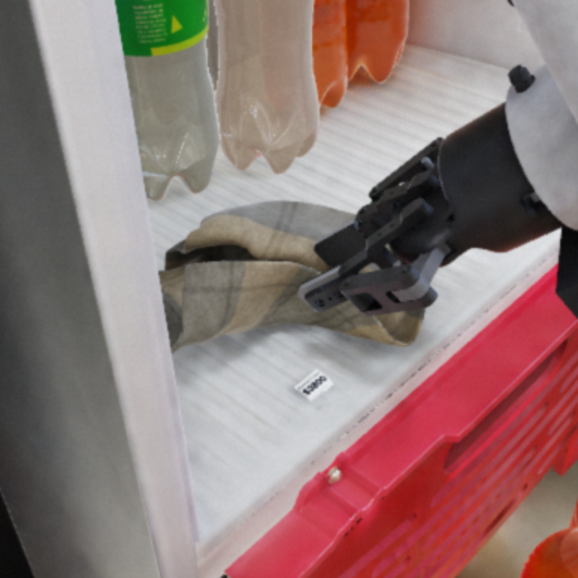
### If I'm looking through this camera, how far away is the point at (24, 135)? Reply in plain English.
Looks like 0.334 m.

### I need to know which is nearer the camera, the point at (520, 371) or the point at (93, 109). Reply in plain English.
The point at (93, 109), it seems.

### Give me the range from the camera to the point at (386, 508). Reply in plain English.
About 0.617 m from the camera.

